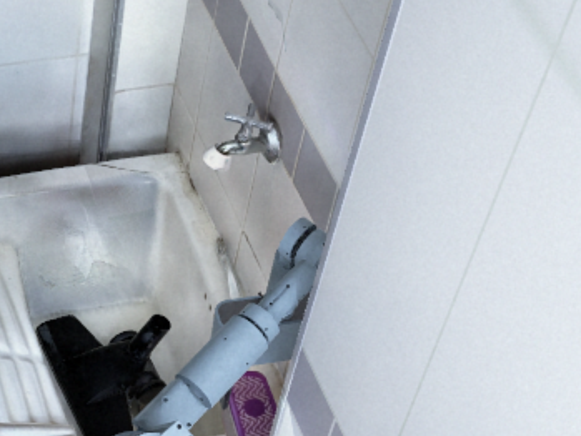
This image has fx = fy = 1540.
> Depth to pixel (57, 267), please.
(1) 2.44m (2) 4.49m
(1)
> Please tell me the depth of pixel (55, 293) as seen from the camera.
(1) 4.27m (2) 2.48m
(2)
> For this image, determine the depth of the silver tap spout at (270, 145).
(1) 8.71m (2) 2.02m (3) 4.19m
(2)
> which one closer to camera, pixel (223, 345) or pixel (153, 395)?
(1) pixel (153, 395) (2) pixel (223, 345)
(2)
